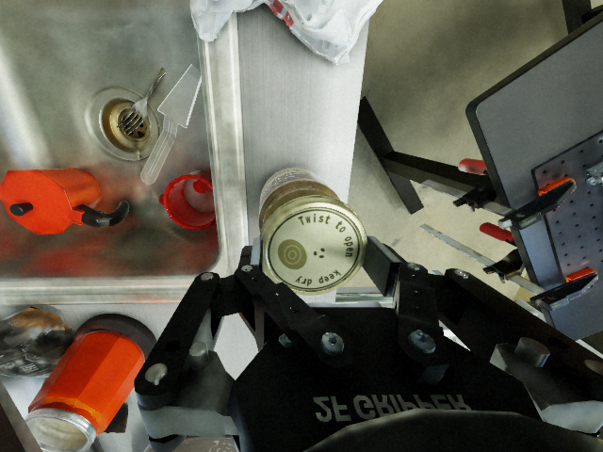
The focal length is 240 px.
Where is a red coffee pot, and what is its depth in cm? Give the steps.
Location: (64, 204)
Edge pixels: (59, 168), (62, 232)
Size in the image = sqrt((62 - 59)^2 + (232 - 168)^2) = 64 px
True size ≈ 10.1 cm
Depth = focal length * true size / size in the image = 240 * 10.1 / 64 = 37.9 cm
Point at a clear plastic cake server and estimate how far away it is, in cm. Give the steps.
Location: (178, 106)
Edge pixels: (151, 183), (188, 68)
Size in the image = sqrt((188 - 151)^2 + (183 - 68)^2) = 121 px
True size ≈ 19.8 cm
Depth = focal length * true size / size in the image = 240 * 19.8 / 121 = 39.3 cm
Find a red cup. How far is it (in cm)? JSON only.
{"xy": [174, 201], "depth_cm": 40.2}
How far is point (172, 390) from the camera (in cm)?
6.5
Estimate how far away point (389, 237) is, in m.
1.322
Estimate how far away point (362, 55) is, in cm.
21.5
